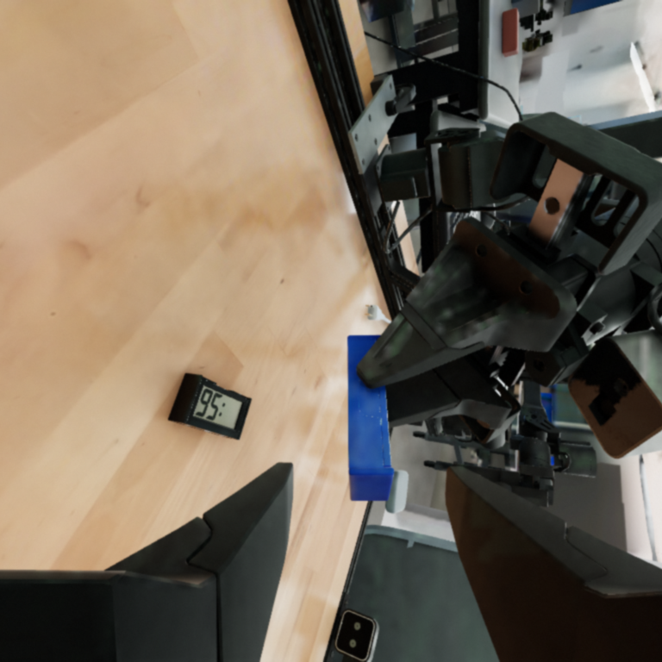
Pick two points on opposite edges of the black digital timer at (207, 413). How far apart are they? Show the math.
Actual size ≈ 3.2 cm
Edge pixels: (203, 430), (217, 385)
Size in pixels = √((217 − 203)² + (430 − 385)²) = 47 px
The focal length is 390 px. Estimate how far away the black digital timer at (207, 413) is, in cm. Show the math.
Depth = focal length × actual size ÷ size in pixels = 390 × 3.2 ÷ 47 = 26.6 cm
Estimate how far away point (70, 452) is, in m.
0.207
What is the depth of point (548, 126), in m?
0.130
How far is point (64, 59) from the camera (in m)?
0.197
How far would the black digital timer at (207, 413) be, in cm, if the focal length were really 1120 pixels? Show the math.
Depth = focal length × actual size ÷ size in pixels = 1120 × 3.2 ÷ 47 = 76.3 cm
